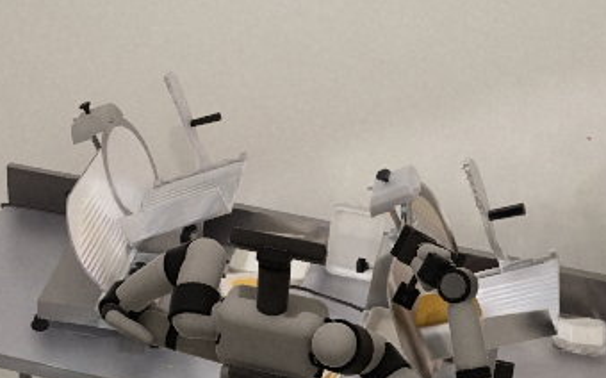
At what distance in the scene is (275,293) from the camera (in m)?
2.075

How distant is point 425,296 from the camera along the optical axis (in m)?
2.522

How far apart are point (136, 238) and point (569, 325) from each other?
3.623 ft

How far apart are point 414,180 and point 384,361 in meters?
0.605

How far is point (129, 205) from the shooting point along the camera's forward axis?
2866mm

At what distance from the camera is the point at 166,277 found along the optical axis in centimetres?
223.1

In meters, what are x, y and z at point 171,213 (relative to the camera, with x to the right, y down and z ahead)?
(-0.313, 0.058, 2.746)

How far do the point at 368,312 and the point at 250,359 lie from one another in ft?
2.183

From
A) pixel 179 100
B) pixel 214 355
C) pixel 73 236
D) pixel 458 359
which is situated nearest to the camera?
pixel 458 359

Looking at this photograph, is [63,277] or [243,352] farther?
[63,277]

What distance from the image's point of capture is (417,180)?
2679 millimetres

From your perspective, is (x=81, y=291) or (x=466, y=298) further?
(x=81, y=291)

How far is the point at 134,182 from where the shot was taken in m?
2.933

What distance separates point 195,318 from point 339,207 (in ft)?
3.217

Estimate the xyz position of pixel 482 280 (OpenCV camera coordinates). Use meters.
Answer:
(0.407, 0.209, 2.630)

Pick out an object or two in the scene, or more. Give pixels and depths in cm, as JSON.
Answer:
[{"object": "silver deli slicer", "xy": [510, 309], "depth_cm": 250.0}, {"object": "foam tray", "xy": [585, 327], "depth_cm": 290.8}]

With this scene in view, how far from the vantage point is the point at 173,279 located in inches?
87.59

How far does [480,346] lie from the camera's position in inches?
80.87
